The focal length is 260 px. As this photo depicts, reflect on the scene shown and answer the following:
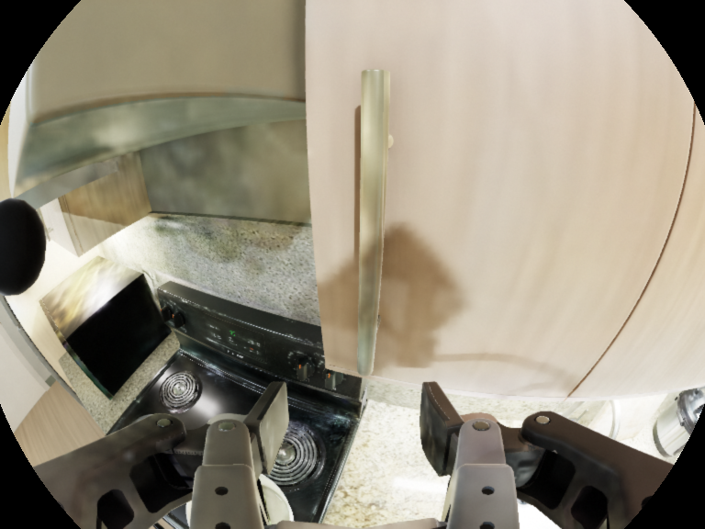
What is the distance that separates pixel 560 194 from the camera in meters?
0.107

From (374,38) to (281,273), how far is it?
55.7cm

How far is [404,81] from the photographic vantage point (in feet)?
0.346

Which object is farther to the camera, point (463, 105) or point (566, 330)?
point (566, 330)

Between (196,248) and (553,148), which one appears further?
(196,248)

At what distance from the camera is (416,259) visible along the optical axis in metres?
0.155

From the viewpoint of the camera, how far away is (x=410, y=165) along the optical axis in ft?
0.420

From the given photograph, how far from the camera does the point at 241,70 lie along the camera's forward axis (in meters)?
0.080

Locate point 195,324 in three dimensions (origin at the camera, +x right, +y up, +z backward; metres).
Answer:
(-0.492, -0.189, -0.706)

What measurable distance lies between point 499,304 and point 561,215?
0.230 feet

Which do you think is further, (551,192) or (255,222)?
(255,222)

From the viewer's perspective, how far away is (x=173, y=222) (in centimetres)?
64.7

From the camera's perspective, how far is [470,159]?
11.6cm

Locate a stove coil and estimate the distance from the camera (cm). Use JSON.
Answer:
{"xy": [289, 451], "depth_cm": 57.1}

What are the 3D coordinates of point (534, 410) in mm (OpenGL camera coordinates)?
(592, -473, -610)

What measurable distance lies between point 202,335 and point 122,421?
0.491 meters

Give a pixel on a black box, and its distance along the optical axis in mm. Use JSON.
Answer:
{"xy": [124, 305], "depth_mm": 726}

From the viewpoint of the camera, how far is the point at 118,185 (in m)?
0.538

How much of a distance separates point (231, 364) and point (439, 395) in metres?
0.859
